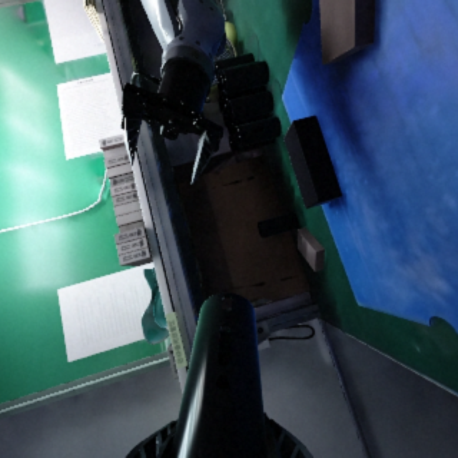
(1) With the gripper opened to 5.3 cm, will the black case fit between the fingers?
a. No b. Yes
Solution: a
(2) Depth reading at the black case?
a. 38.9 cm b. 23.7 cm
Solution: a
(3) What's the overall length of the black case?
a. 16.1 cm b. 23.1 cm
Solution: a
